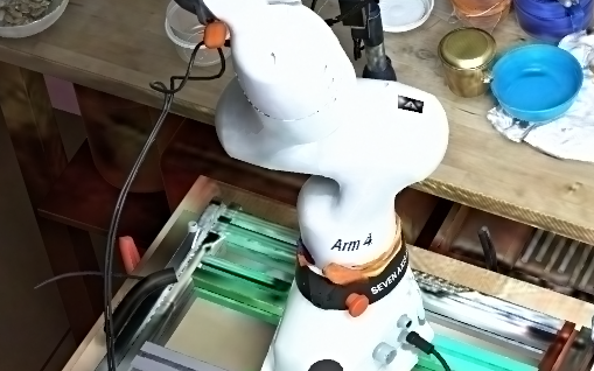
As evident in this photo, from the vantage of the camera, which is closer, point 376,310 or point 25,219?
point 376,310

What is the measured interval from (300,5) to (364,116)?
0.765ft

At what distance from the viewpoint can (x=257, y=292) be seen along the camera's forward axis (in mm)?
3064

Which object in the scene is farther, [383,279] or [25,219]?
[25,219]

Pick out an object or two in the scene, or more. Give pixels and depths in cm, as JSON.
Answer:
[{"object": "light blue bowl", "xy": [553, 78], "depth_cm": 322.2}, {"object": "blue container", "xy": [535, 28], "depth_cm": 325.5}]

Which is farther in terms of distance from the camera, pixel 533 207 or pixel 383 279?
pixel 533 207

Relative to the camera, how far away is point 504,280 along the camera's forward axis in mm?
3088

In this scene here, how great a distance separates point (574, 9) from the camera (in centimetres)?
321.0

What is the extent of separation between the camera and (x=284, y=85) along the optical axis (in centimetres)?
251.4

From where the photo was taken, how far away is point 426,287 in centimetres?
305.3

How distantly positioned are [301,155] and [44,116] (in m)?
1.003

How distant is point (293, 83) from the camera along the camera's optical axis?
8.249ft

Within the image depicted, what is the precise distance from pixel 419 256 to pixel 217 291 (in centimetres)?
25.1

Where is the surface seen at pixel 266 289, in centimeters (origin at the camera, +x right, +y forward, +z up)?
(-3.6, 307.9, -12.5)

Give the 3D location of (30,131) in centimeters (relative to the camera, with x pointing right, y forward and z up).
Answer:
(-37.8, 368.0, 7.7)

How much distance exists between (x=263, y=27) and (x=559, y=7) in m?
0.803

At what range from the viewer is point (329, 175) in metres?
2.768

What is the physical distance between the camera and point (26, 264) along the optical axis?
14.194 feet
